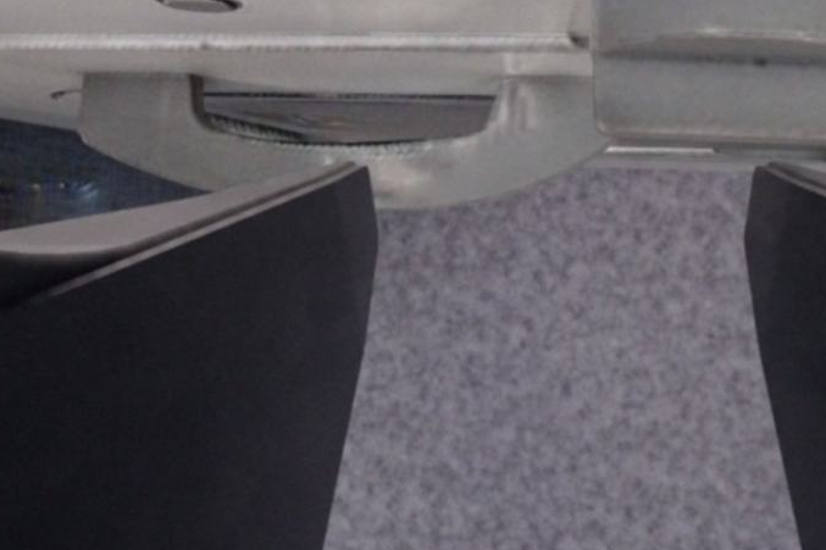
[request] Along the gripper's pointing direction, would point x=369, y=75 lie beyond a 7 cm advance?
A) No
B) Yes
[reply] B
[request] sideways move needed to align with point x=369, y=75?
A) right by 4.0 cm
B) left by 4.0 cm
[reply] B
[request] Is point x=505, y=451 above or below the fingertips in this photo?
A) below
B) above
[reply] A
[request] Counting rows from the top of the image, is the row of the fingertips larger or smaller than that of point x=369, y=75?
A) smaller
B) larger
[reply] B
